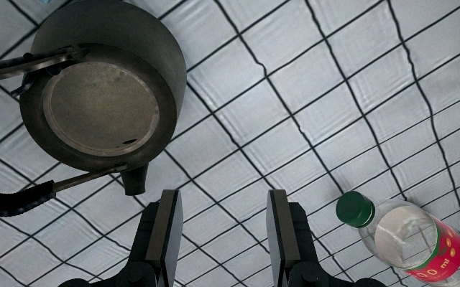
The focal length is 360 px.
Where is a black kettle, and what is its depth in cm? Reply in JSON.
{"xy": [105, 124], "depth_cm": 25.0}
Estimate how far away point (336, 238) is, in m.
0.373
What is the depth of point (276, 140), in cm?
28.3
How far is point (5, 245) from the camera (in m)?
0.305
